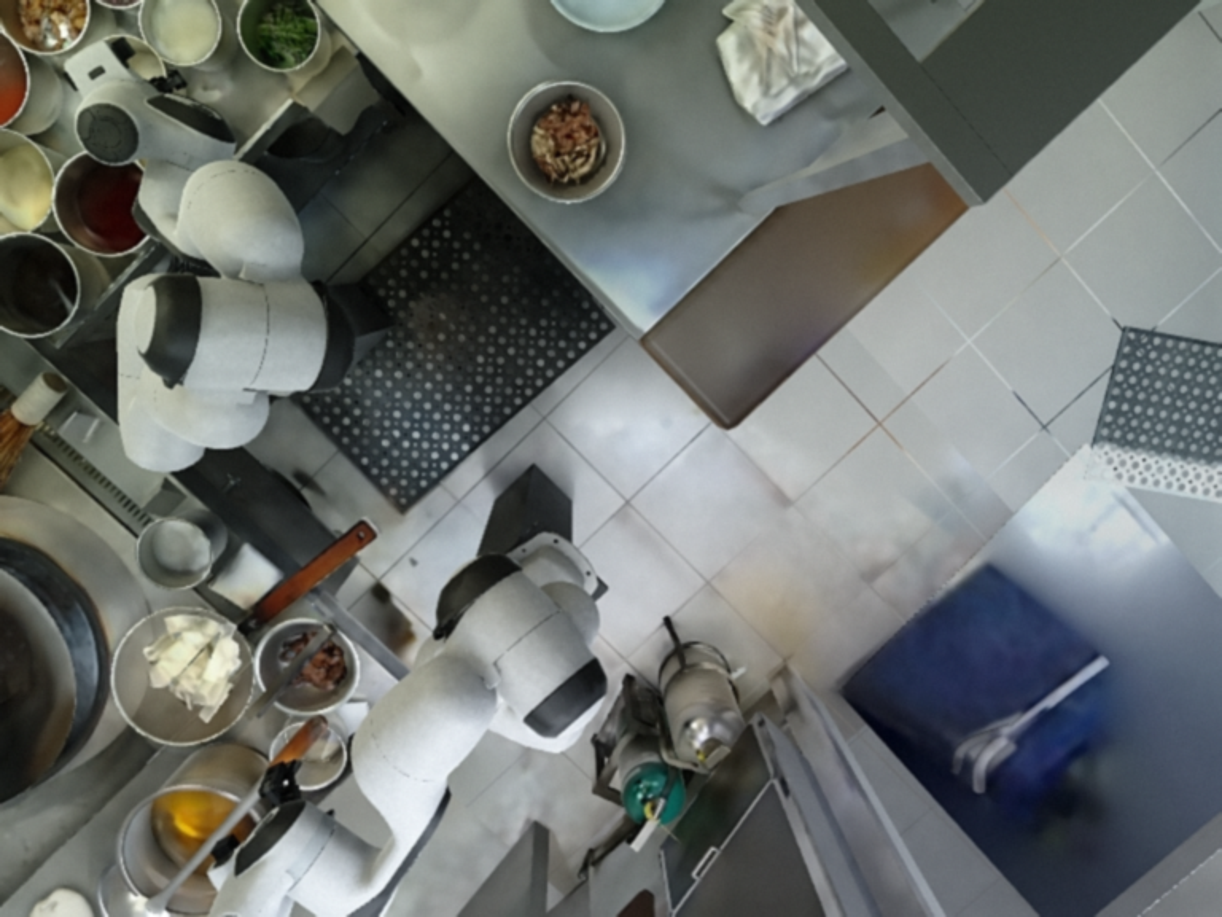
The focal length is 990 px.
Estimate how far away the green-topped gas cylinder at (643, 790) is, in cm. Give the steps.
True size ≈ 14.2 cm
Opposite edges: (620, 793), (684, 786)
Apparent size = √((684 - 620)² + (793 - 786)²) = 64 px
Distance from the camera = focal length × true size / apparent size = 990 × 14.2 / 64 = 219.7 cm
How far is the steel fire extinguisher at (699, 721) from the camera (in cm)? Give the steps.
True size ≈ 19.3 cm
Opposite edges: (658, 737), (738, 707)
Apparent size = √((738 - 658)² + (737 - 707)²) = 85 px
Distance from the camera = focal length × true size / apparent size = 990 × 19.3 / 85 = 224.8 cm
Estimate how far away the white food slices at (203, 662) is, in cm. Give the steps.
True size ≈ 13.6 cm
Opposite edges: (162, 635), (228, 678)
Apparent size = √((228 - 162)² + (678 - 635)²) = 79 px
Distance from the camera = focal length × true size / apparent size = 990 × 13.6 / 79 = 170.4 cm
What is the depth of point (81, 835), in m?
1.799
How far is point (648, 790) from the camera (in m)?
2.186
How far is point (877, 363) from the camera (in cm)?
249.5
